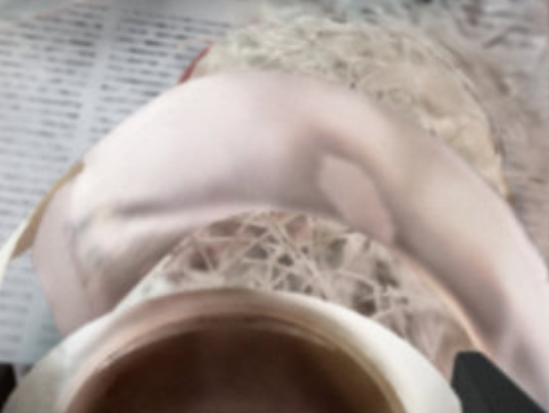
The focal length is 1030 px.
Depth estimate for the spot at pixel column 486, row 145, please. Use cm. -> The depth is 32.7 centimeters.
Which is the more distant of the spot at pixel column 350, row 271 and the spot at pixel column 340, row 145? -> The spot at pixel column 350, row 271 is deeper.
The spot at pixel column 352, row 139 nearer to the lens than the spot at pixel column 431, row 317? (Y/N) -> Y.
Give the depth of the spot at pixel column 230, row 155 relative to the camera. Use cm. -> Its depth is about 16.2 centimeters.
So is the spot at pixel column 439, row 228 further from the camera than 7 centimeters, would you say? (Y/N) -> Y.
